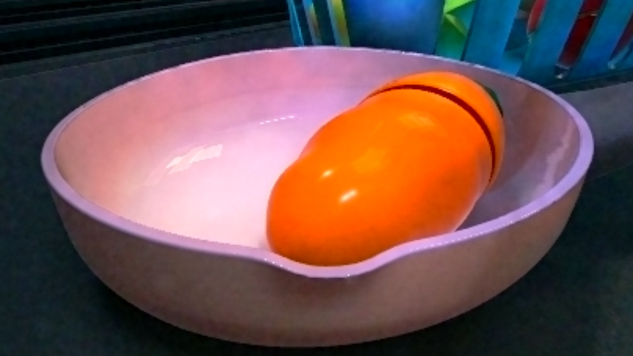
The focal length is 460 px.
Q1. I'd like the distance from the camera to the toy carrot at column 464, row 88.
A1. ~10.1 centimetres.

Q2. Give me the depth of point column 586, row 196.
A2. ~13.0 centimetres.

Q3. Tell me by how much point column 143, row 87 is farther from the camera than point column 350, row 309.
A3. ~7.1 centimetres.

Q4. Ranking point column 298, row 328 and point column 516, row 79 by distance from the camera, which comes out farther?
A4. Point column 516, row 79.

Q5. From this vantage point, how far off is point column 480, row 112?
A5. ~9.9 centimetres.

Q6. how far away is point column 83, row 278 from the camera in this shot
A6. ~11.0 centimetres.

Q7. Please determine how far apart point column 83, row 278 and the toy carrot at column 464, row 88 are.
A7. ~9.7 centimetres.

